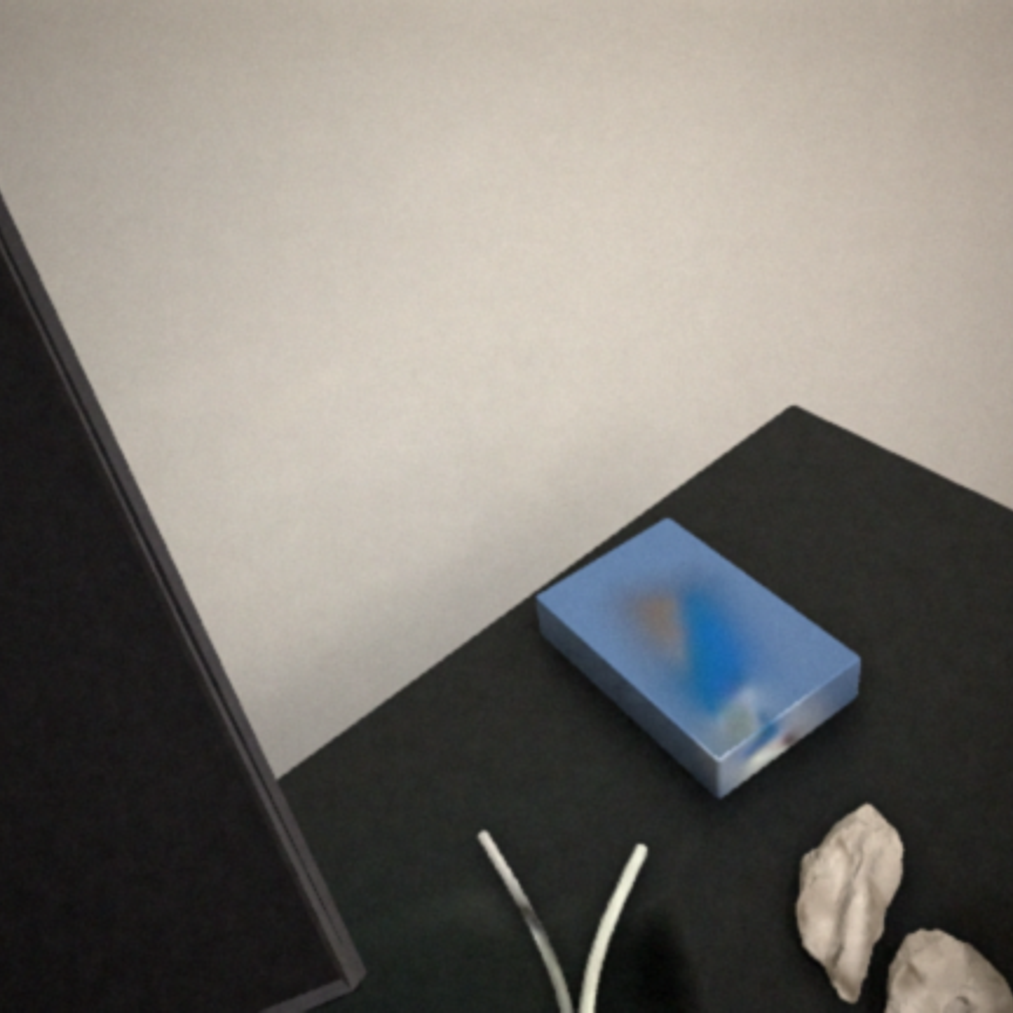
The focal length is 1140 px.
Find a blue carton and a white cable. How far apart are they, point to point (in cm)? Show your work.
Blue carton: pixel (711, 634), depth ≈ 46.0 cm
White cable: pixel (566, 997), depth ≈ 37.3 cm
Gap in the image plane ≈ 12.5 cm
Depth gap = 46.0 − 37.3 = 8.7 cm
Distance = √(gap in the image plane² + depth gap²) = √(12.5² + 8.7²) = 15.2 cm
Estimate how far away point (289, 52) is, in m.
0.404
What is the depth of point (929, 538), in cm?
52.2
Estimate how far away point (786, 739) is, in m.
0.436
